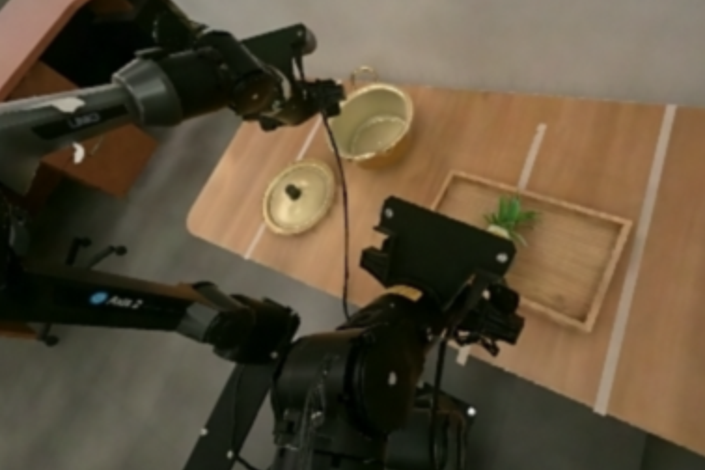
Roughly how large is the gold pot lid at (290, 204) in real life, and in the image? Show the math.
Physical size ≈ 16.8 cm
Edges: (267, 227), (328, 167)
Size in the image = √((328 − 267)² + (227 − 167)²) = 86 px
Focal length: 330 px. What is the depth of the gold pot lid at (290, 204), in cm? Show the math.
Depth = focal length × physical size / size in the image = 330 × 16.8 / 86 = 64.5 cm
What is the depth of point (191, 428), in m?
1.379
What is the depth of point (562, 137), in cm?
53.0
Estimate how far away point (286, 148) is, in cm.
73.1
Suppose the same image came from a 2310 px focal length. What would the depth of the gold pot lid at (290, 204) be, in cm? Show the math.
Depth = focal length × physical size / size in the image = 2310 × 16.8 / 86 = 451.3 cm
